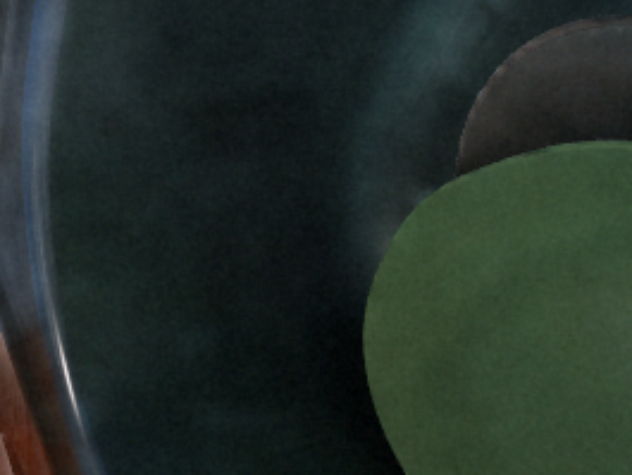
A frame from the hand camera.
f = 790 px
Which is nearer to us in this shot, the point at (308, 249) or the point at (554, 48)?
point at (554, 48)
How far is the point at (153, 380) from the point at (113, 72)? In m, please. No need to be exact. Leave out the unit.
0.13
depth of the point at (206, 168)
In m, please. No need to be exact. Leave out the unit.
0.36
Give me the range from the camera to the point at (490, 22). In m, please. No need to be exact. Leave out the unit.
0.34
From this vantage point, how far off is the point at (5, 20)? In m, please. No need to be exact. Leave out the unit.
0.32
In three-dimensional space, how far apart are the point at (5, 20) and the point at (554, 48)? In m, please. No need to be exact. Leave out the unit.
0.21
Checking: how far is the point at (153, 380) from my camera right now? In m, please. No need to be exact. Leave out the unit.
0.35
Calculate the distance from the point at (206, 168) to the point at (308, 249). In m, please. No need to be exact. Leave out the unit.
0.07
